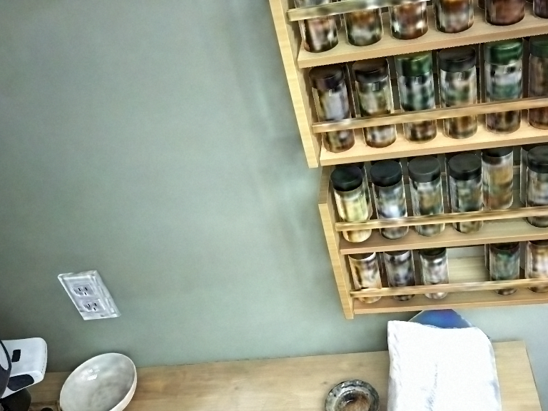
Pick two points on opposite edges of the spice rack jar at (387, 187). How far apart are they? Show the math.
Physical size ≈ 7.5 cm
Edges: (384, 160), (391, 217)
Size in the image = √((391 − 384)² + (217 − 160)²) = 57 px
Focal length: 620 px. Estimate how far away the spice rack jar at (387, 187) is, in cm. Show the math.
Distance from the camera = focal length × physical size ÷ size in the image = 620 × 7.5 ÷ 57 = 81.6 cm
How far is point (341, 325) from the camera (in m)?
1.102
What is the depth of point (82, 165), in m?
0.911
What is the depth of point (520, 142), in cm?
71.6
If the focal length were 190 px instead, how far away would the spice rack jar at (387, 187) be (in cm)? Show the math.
Distance from the camera = focal length × physical size ÷ size in the image = 190 × 7.5 ÷ 57 = 25.0 cm
